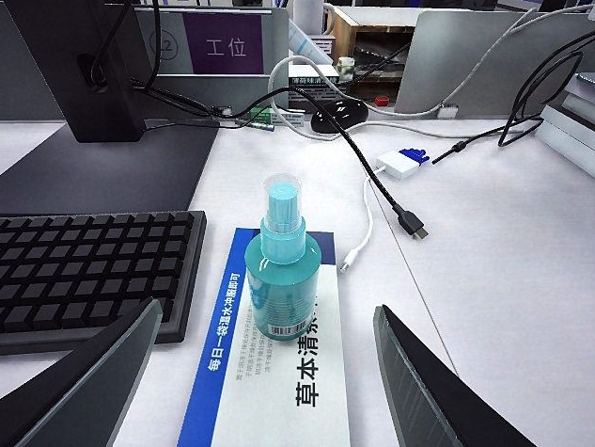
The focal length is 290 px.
<question>Not the pixel distance, the real one: how far is the black cable @ column 418, row 231 from the clear cylinder @ column 278, row 199? Use a full sentence.</question>
<answer>A string stretched from the black cable @ column 418, row 231 to the clear cylinder @ column 278, row 199 would measure 23.0 centimetres.</answer>
<question>In this picture, how far from the camera is the book @ column 580, row 150? Use a full sentence.</question>
<answer>The distance between the lens and the book @ column 580, row 150 is 43.6 centimetres.</answer>
<question>Along the optical axis, what's the offset from the teal spray bottle @ column 284, row 315 to the black cable @ column 418, row 231? Use a full sentence.</question>
<answer>Taking the teal spray bottle @ column 284, row 315 as the reference, the black cable @ column 418, row 231 is farther away by 13.5 centimetres.</answer>
<question>Where along the depth axis is the surface at column 180, row 69, counting from the camera? Use a full sentence.</question>
<answer>The distance from the camera to the surface at column 180, row 69 comes out to 45.5 centimetres.</answer>
